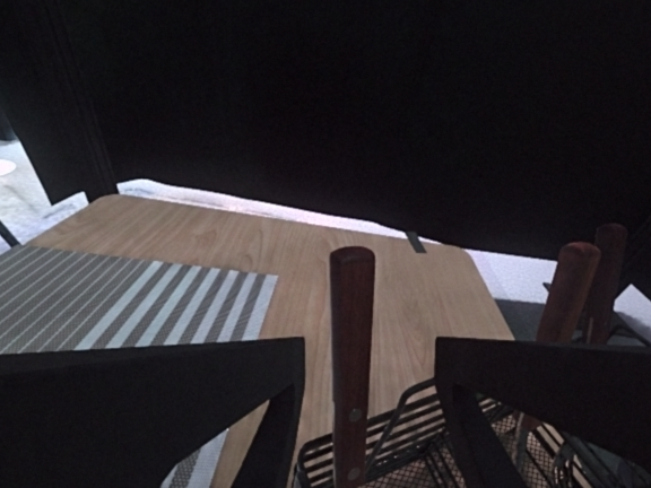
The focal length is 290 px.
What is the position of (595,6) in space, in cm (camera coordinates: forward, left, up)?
(77.8, -79.4, 69.7)

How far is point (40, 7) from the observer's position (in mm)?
918

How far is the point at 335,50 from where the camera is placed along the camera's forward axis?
1023mm

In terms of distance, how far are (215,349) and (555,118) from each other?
1.319 metres

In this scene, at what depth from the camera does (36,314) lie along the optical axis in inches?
11.94

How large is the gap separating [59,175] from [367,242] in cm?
130.7

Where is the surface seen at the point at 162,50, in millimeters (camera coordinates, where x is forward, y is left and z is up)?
(1152, 593, 720)

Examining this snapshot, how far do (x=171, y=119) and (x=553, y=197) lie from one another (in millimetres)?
1632

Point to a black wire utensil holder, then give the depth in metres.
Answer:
(398, 462), 0.188 metres

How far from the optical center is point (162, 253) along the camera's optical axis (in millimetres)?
395

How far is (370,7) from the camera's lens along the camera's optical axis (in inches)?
36.67

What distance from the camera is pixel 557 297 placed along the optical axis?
0.123m

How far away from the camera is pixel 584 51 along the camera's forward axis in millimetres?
838

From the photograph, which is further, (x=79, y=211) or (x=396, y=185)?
(x=396, y=185)

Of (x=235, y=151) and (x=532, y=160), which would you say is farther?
(x=235, y=151)

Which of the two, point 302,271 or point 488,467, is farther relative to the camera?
point 302,271

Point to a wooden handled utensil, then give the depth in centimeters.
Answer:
(565, 301), 12.0 centimeters

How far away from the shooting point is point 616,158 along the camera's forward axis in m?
1.033

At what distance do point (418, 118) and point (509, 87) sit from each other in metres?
0.316
